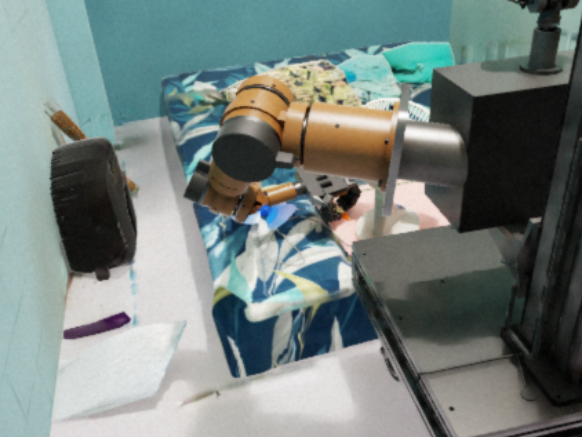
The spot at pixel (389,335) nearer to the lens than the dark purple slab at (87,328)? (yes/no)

Yes

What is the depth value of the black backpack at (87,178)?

About 1.89 m

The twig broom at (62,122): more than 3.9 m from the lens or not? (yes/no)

No

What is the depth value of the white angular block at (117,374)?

About 1.52 m

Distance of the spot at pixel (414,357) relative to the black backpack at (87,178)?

About 1.28 m

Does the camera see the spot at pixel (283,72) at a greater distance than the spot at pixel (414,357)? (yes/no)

Yes

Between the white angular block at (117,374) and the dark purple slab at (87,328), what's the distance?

About 0.34 m

